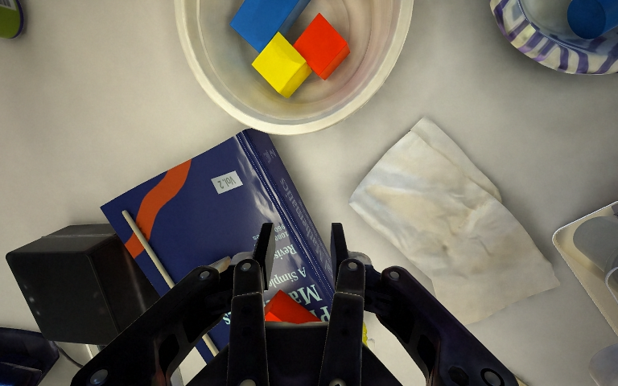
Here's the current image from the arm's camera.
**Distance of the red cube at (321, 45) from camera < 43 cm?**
Yes

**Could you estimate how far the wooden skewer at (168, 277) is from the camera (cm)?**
Around 27.1 cm.

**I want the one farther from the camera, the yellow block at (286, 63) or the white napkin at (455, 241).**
That's the white napkin.

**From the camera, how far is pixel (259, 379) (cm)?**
Estimated at 7.6 cm.

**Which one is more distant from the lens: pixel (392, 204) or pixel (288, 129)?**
Pixel (392, 204) is further away.

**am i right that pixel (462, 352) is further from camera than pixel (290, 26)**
No

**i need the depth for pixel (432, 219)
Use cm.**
Somewhere near 23.6 cm.

